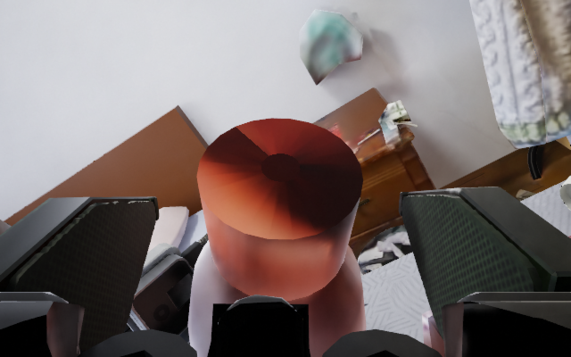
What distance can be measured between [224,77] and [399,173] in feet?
2.685

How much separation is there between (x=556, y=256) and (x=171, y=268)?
8.91 inches

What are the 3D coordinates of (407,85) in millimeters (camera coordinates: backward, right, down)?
(-1591, 478, -366)

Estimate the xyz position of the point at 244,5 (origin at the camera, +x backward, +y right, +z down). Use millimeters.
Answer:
(-1480, -152, -631)

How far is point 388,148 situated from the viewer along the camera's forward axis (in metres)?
1.070

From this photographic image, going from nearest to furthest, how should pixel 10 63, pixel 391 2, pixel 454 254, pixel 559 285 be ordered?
pixel 559 285 < pixel 454 254 < pixel 391 2 < pixel 10 63

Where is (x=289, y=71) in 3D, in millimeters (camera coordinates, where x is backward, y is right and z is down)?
(-1577, 16, -415)

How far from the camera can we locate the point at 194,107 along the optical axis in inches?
64.74

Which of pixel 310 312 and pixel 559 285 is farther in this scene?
pixel 310 312

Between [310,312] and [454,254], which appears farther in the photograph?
[310,312]

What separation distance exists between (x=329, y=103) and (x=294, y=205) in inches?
62.60

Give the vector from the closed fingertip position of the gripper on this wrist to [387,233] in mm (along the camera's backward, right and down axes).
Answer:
(-1043, 289, 147)

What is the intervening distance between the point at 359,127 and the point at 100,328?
4.146 feet

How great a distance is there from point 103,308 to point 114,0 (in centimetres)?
167.3

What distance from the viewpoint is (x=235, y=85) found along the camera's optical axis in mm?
1603

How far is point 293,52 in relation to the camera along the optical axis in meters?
1.546

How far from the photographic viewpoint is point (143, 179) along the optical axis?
1715 mm

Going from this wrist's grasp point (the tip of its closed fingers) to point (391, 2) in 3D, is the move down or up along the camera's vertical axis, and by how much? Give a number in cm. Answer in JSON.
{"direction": "up", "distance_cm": 64.5}

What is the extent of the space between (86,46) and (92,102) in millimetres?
216

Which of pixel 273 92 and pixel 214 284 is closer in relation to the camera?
pixel 214 284

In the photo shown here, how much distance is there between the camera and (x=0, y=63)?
1.584 metres

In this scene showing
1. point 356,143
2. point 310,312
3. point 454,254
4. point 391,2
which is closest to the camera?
point 454,254

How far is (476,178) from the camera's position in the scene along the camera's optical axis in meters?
1.688

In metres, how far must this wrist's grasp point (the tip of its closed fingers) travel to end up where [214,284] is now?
0.025

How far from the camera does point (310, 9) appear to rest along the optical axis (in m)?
1.481

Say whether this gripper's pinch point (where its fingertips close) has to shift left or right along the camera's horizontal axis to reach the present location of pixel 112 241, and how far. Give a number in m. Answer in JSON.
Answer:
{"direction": "left", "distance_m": 0.030}

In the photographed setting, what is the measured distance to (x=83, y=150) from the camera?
1.733 meters
